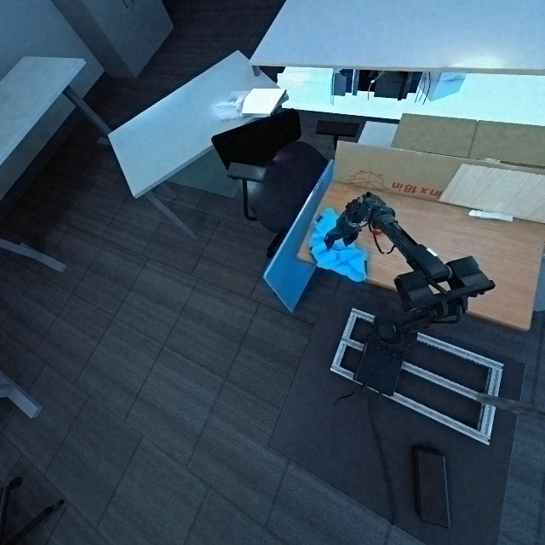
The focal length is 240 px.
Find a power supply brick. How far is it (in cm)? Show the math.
Position in the image: (431, 487)
Endpoints: (414, 488), (446, 485)
Size in the image = √((446 - 414)² + (488 - 485)²) = 32 px
Real size ≈ 7.0 cm
Depth = focal length × real size / size in the image = 240 × 7.0 / 32 = 52.5 cm
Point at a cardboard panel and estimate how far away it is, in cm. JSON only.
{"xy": [393, 169], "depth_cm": 77.1}
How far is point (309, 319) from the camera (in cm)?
144.7
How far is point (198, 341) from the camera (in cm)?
155.4
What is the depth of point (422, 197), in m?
0.81
